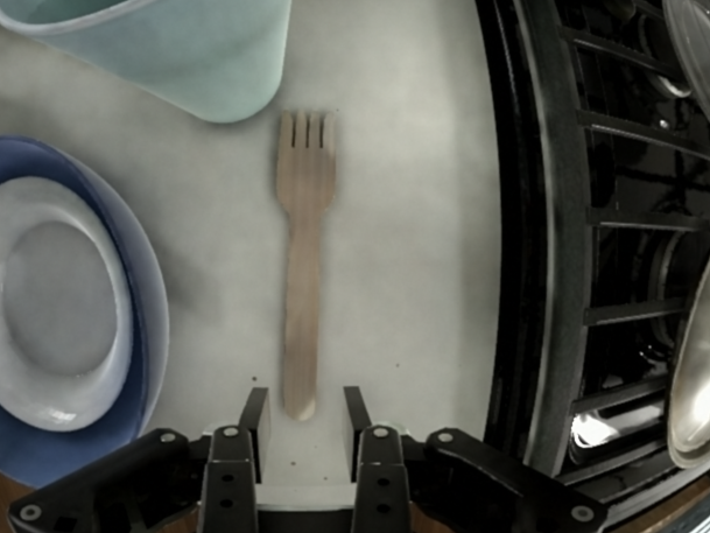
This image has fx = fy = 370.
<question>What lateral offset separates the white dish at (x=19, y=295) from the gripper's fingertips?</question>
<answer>left by 17.6 cm</answer>
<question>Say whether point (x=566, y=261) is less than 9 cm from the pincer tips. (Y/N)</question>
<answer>N</answer>
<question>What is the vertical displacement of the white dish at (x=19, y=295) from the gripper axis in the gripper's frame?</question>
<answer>up by 4.1 cm</answer>
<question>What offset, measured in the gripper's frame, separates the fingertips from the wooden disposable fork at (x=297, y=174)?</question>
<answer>left by 0.4 cm; up by 10.2 cm; forward by 3.8 cm</answer>
